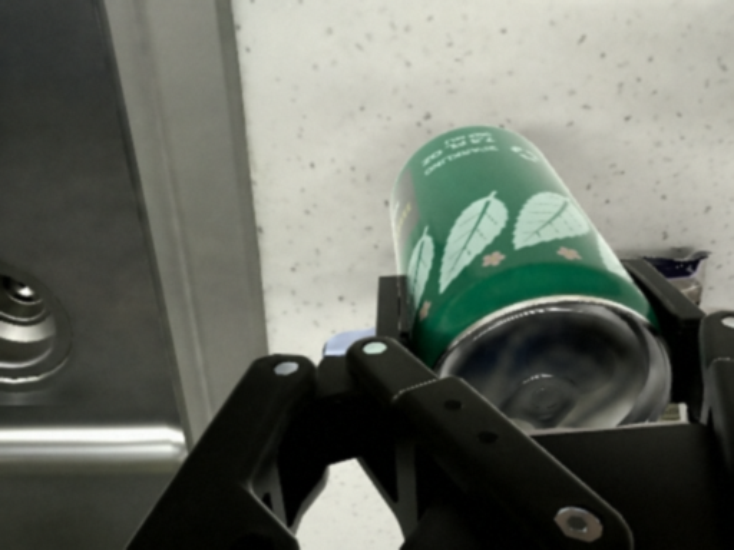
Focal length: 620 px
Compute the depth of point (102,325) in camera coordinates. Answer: 46 centimetres
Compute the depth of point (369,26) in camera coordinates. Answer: 23 centimetres
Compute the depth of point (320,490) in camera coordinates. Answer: 12 centimetres
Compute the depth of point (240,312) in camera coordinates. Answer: 29 centimetres
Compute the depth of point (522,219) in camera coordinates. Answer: 14 centimetres
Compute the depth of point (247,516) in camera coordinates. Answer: 8 centimetres
